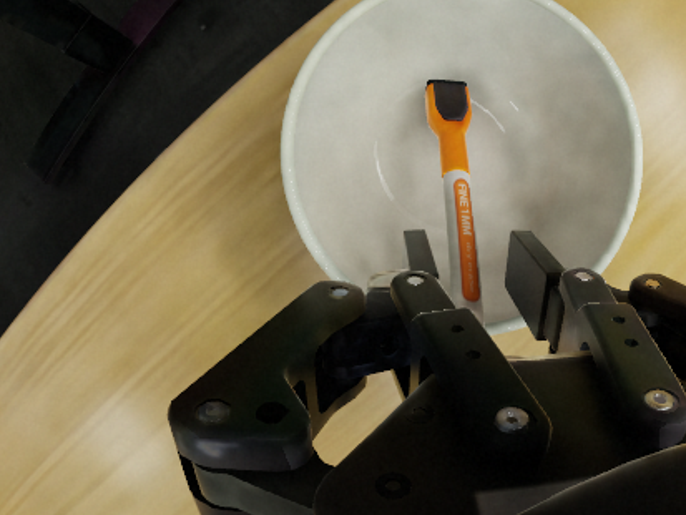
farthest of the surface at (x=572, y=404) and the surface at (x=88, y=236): The surface at (x=88, y=236)
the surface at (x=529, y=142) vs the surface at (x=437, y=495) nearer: The surface at (x=437, y=495)
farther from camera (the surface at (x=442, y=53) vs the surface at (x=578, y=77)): The surface at (x=442, y=53)
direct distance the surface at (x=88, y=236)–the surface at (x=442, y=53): 191 millimeters
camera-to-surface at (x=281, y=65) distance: 227 millimeters
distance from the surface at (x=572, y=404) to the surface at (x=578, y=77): 146 millimeters
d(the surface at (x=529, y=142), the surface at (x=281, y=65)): 119 millimeters
